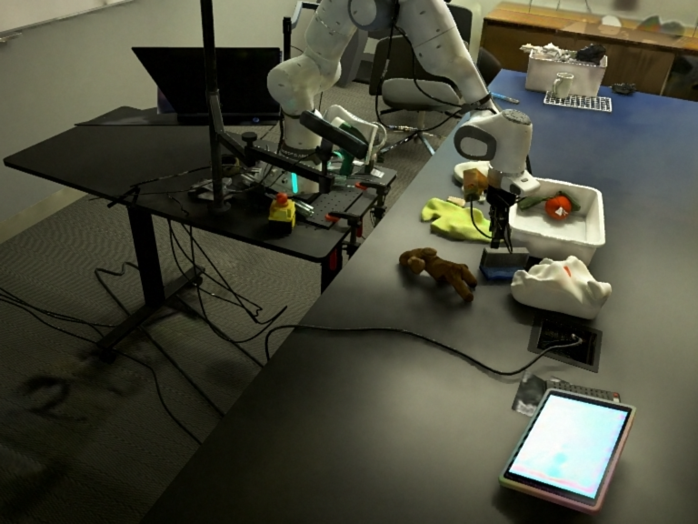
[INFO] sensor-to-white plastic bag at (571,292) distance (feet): 5
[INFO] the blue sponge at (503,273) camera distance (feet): 5
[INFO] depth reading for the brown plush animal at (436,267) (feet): 5
